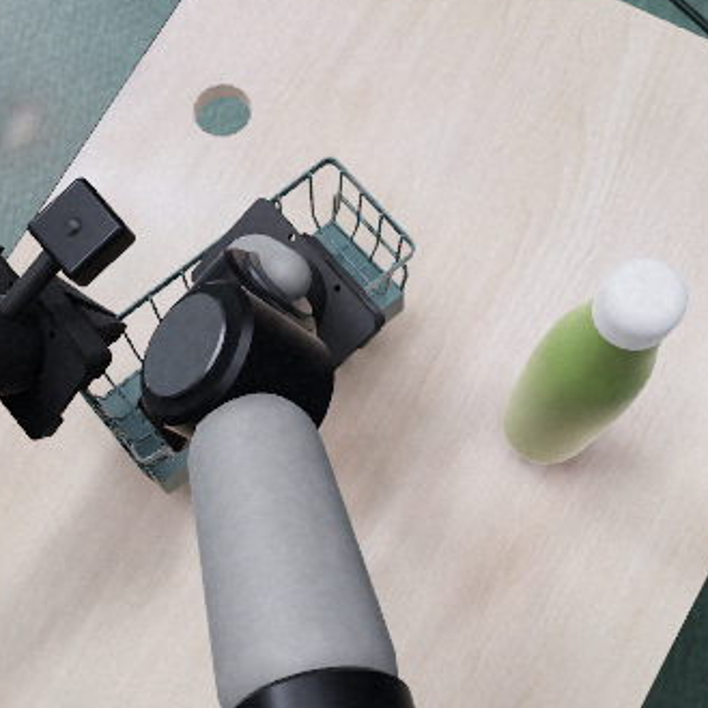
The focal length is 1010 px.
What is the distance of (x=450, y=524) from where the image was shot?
2.519ft

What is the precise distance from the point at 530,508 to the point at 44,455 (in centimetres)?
37.9

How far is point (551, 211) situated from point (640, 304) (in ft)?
1.093

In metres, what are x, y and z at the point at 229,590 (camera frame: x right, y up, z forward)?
(-0.041, -0.078, 0.327)

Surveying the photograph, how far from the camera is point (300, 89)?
0.885 meters

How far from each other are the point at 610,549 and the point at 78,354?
16.86 inches

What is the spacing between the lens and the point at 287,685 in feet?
0.968

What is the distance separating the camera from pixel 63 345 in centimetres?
56.1

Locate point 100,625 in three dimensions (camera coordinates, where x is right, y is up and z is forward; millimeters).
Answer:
(-191, -204, 733)

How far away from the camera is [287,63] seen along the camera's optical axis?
0.893 m

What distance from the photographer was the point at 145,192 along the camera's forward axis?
85.0 cm

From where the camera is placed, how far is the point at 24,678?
0.717 metres

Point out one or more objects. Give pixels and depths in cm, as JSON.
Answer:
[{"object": "green bottle", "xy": [545, 394], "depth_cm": 64.5}, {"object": "dark gray wire basket", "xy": [362, 265], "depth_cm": 75.0}]

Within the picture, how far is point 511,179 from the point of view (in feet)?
2.830
